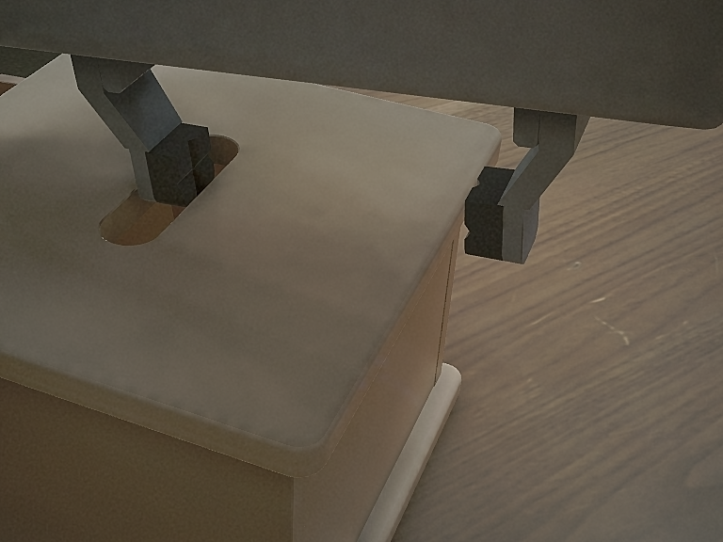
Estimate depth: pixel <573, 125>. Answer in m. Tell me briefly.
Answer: 0.225 m.
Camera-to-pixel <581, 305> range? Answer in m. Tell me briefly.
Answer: I'd say 0.436 m.
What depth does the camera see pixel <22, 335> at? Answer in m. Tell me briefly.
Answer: It's about 0.238 m away.
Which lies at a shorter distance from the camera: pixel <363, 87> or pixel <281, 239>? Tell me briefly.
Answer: Pixel <363, 87> is closest.
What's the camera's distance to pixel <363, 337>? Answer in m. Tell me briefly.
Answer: Maybe 0.243 m.
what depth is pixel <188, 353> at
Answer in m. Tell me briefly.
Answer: Roughly 0.236 m.
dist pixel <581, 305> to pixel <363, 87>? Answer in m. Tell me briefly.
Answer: My estimate is 0.231 m.
